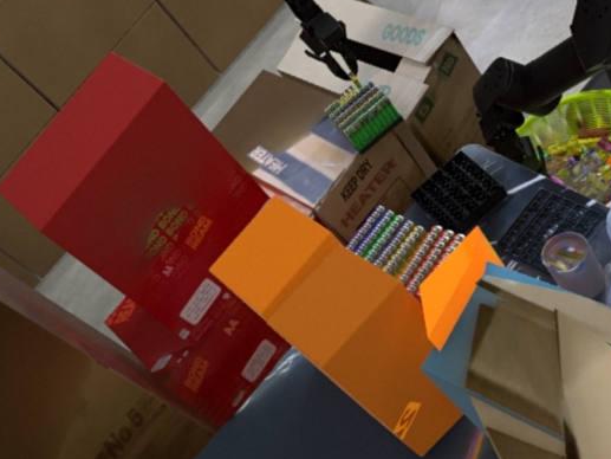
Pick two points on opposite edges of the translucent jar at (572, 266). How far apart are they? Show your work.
Real size ≈ 6.4 cm
Opposite edges: (553, 277), (594, 255)
Size in pixels = √((594 − 553)² + (277 − 255)²) = 47 px
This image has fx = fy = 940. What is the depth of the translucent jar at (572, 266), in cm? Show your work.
Distance from the camera = focal length × real size / size in pixels = 940 × 6.4 / 47 = 128.0 cm
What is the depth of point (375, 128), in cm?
206.9
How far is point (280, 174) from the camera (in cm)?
221.7
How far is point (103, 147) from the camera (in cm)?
176.9
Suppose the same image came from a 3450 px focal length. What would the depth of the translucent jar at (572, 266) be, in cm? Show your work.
Distance from the camera = focal length × real size / size in pixels = 3450 × 6.4 / 47 = 469.8 cm
